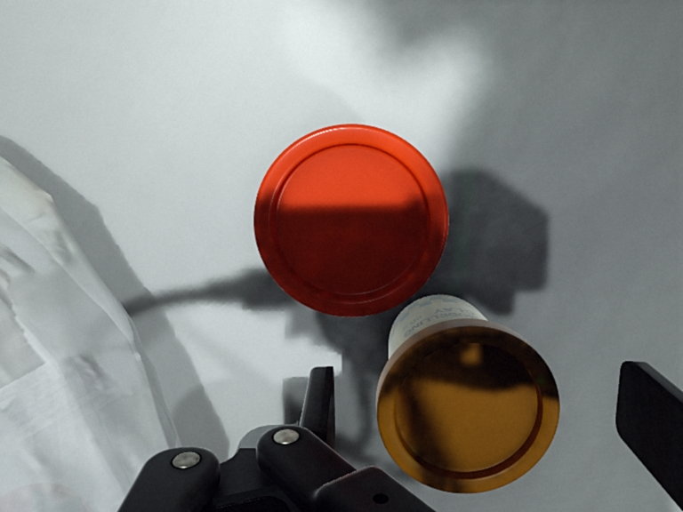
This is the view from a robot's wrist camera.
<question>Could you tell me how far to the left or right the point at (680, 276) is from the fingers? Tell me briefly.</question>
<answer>Best guess: 84 mm right.</answer>
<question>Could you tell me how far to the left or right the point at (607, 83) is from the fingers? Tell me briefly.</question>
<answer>Best guess: 51 mm right.</answer>
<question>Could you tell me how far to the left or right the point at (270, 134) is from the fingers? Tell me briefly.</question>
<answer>Best guess: 63 mm left.</answer>
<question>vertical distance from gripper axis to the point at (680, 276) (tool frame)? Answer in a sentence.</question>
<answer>Offset is 20 mm up.</answer>
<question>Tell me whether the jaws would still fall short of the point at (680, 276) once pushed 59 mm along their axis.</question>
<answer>No.</answer>
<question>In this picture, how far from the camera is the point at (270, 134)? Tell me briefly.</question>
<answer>Around 196 mm.</answer>
